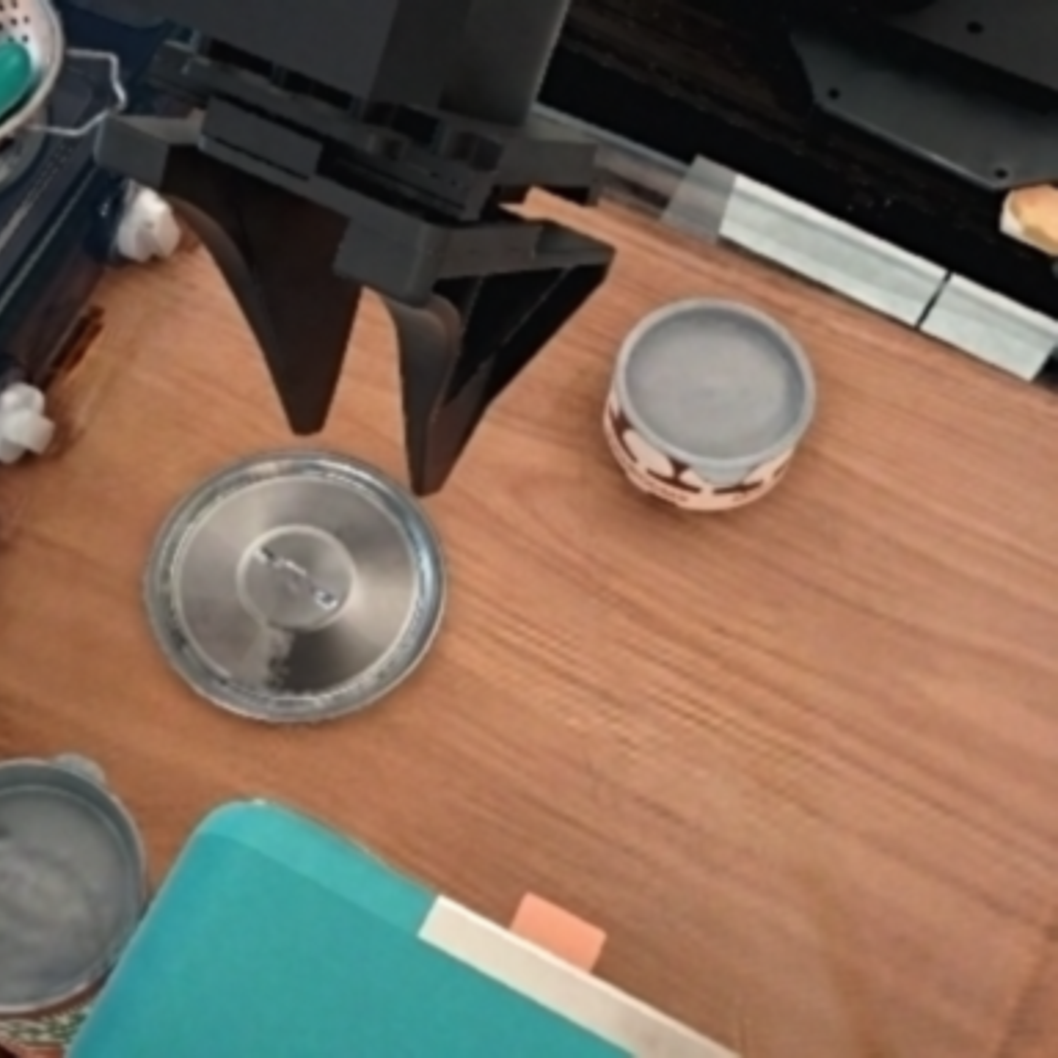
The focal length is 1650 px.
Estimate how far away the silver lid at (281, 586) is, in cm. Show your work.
True size ~ 9.9 cm
Edges: (146, 586), (445, 586)
Size in the image = 445 - 146 = 299 px
Depth = focal length * true size / size in the image = 1650 * 9.9 / 299 = 54.6 cm
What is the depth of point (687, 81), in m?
0.704
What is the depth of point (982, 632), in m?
0.542
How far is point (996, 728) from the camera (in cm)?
52.7
